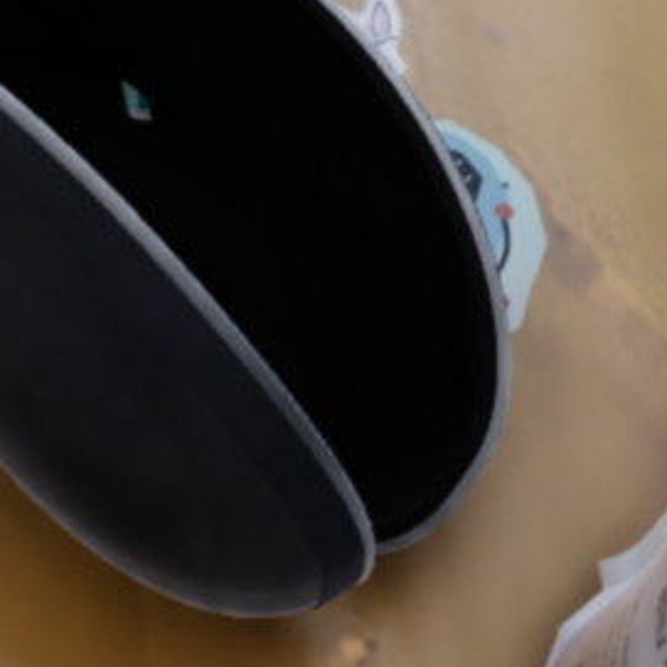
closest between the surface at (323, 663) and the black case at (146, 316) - The black case at (146, 316).
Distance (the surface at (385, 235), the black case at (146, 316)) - 9.5 centimeters.
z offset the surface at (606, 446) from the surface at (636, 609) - 6.1 centimeters.
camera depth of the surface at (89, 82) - 35.1 centimeters.
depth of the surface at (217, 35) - 33.3 centimeters.
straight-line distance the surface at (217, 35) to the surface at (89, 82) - 3.3 centimeters.
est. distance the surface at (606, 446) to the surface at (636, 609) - 6.4 centimeters.
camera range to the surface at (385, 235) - 32.5 centimeters.
